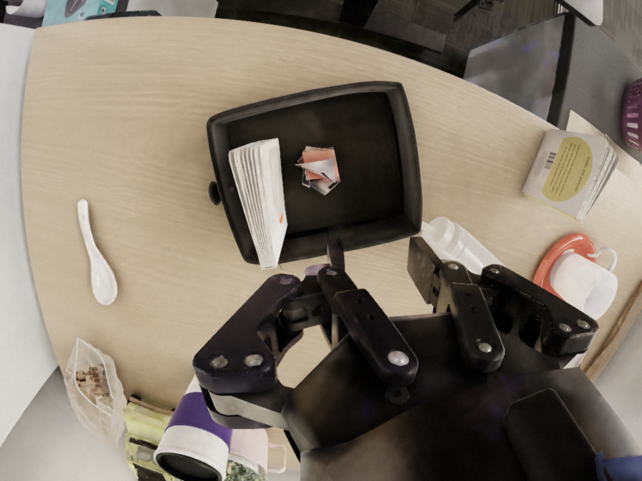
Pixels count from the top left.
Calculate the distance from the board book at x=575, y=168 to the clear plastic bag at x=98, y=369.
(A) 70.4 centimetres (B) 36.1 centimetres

A

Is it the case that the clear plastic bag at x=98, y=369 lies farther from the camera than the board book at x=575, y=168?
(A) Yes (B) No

A

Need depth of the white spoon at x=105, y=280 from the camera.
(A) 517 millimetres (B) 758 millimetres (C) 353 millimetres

C

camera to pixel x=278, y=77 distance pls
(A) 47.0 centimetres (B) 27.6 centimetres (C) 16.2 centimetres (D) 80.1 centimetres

B

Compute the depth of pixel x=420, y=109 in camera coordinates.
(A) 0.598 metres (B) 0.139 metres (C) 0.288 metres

C

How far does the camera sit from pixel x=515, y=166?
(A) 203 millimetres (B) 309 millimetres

B

